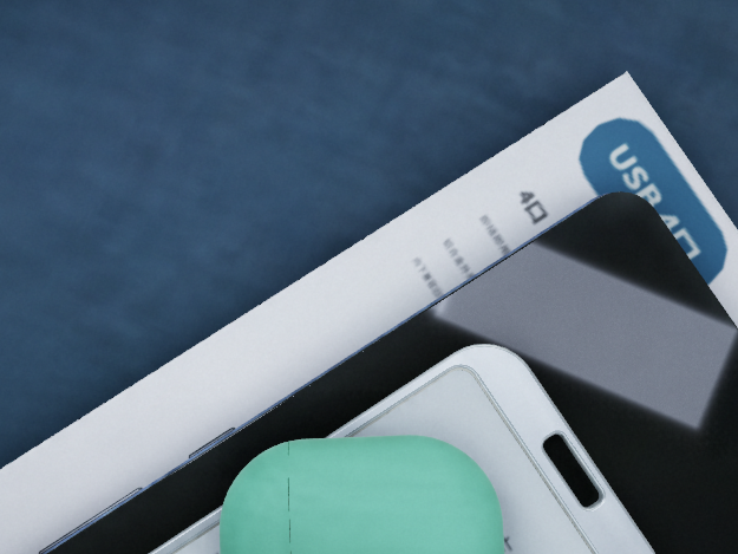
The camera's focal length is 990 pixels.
What's the depth to the surface at (293, 347)?
Answer: Around 18.5 cm
How far back from the lens is the surface at (598, 415)?
Answer: Around 17.6 cm
What's the depth of the surface at (490, 392) in this frame?
Answer: Around 17.3 cm
Report the depth value at the surface at (690, 507).
Answer: Around 17.4 cm
Say the depth of the surface at (697, 298).
Answer: Around 18.0 cm
Range to the surface at (441, 208)?
Answer: Around 19.0 cm
Find the depth of the surface at (358, 333).
Answer: Around 18.6 cm
